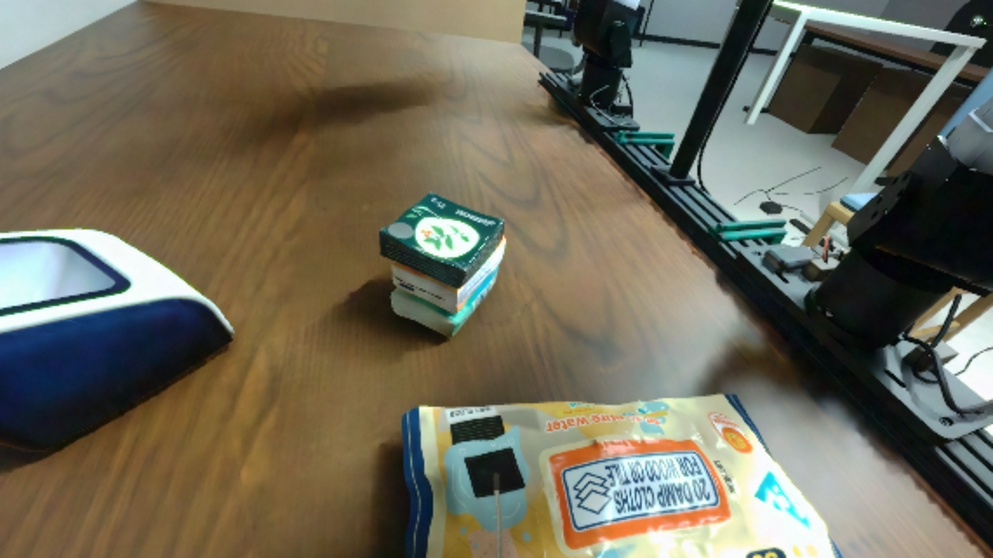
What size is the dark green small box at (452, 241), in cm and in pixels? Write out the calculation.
Actual size: about 6.4 cm
Endpoints: (398, 217), (488, 258)
Apparent size = sqrt((488 - 398)^2 + (258 - 217)^2) = 99 px
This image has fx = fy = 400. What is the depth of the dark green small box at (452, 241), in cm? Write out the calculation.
Depth = focal length * actual size / apparent size = 400 * 6.4 / 99 = 25.9 cm
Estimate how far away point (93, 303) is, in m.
0.182
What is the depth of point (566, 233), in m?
0.413
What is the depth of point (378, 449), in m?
0.223
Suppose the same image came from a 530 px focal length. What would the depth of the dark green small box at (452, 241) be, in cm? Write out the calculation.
Depth = focal length * actual size / apparent size = 530 * 6.4 / 99 = 34.3 cm
